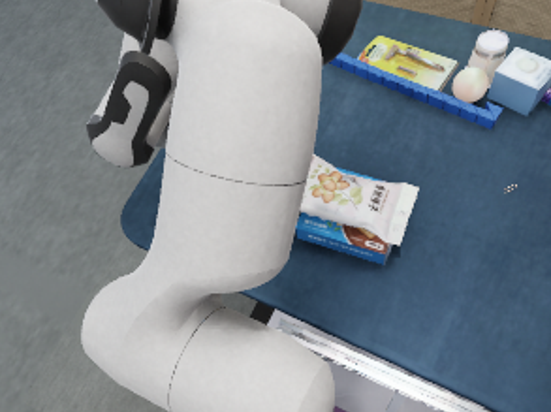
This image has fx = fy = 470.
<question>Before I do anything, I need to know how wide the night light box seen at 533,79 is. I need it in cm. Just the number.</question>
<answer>9.5</answer>
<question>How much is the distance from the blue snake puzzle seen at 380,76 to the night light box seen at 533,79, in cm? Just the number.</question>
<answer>27.6</answer>
